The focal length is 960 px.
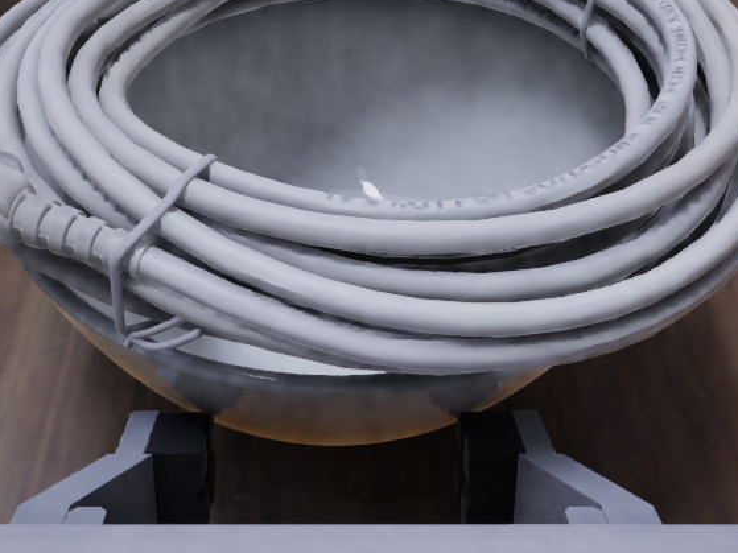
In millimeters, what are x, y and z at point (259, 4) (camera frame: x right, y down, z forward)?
(-26, -64, 224)

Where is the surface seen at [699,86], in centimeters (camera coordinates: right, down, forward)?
(6.6, -3.8, 19.5)

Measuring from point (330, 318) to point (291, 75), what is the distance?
132 mm

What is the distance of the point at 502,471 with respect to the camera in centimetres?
16.4

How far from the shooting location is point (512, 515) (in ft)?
0.549

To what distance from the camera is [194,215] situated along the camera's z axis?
0.471ft

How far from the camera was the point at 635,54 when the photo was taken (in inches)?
8.17

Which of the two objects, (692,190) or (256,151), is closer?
(692,190)

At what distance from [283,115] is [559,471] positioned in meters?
0.140

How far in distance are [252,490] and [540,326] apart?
0.114 metres

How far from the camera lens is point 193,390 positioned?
0.162 meters

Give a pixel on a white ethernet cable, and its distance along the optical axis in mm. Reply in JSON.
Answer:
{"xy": [143, 221], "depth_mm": 138}

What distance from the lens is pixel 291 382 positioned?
0.501 feet

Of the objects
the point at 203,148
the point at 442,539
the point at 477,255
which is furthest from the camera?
the point at 203,148

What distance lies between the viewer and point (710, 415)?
24.6 cm

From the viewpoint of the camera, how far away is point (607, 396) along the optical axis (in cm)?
25.0

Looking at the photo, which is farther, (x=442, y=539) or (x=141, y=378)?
(x=141, y=378)
